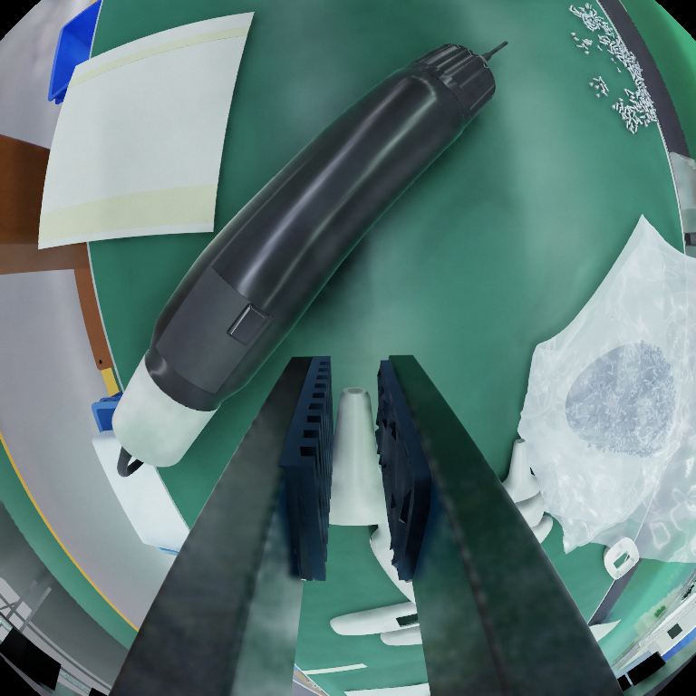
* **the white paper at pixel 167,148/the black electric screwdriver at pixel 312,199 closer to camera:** The black electric screwdriver
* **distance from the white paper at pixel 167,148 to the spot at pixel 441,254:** 13.3cm
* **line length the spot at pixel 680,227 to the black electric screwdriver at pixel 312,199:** 23.0cm
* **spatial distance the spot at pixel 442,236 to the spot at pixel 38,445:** 192.9cm
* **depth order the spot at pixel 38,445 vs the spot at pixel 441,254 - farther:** The spot at pixel 38,445
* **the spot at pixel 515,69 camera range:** 10.1cm
